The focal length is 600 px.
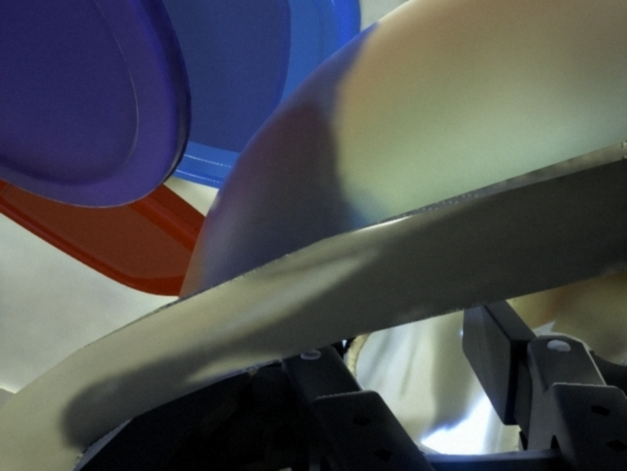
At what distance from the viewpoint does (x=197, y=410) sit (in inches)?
4.13

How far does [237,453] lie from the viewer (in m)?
0.116

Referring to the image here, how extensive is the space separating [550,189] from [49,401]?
0.053m

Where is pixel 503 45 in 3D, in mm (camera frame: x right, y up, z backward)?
(24, 24, -76)

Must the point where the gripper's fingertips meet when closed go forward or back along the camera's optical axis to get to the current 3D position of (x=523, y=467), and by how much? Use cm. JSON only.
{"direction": "back", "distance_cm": 7.8}

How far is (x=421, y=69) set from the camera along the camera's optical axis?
8.3 centimetres

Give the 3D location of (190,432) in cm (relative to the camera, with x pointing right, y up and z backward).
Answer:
(-2.1, -3.3, -10.0)

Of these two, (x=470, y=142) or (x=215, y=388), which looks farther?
(x=215, y=388)

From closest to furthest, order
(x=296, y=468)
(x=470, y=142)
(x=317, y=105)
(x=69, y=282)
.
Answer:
(x=470, y=142), (x=317, y=105), (x=296, y=468), (x=69, y=282)

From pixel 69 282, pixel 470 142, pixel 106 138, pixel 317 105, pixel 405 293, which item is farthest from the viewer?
pixel 69 282

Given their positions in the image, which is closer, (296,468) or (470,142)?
(470,142)

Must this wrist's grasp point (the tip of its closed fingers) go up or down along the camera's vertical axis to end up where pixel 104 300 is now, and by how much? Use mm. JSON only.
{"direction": "down", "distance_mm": 26}

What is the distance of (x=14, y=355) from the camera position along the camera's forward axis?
16.01 inches

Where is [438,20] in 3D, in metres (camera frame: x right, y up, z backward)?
(0.018, 0.031, -0.088)

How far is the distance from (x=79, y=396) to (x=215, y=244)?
0.047 meters

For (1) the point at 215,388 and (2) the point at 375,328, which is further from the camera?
(1) the point at 215,388

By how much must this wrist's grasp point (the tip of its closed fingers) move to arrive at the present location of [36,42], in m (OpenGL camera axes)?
(-0.130, 0.097, -0.059)

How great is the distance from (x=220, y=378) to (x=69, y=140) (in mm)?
243

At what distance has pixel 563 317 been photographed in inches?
9.27

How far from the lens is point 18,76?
0.819 feet

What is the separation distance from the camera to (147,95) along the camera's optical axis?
225 mm

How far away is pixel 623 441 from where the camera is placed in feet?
0.287

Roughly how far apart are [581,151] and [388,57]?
41 millimetres

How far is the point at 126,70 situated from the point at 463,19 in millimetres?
169

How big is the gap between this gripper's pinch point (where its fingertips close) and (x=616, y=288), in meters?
0.109

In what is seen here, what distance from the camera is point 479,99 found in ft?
0.237
